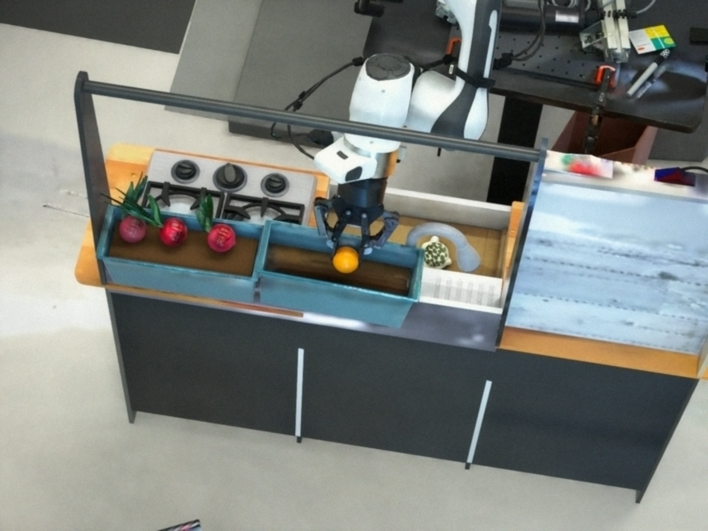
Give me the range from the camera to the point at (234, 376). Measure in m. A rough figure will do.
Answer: 3.1 meters
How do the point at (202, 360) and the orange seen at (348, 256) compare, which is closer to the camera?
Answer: the orange seen at (348, 256)
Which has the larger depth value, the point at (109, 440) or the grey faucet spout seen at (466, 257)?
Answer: the point at (109, 440)
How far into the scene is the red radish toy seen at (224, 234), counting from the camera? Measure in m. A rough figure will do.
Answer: 2.6 meters
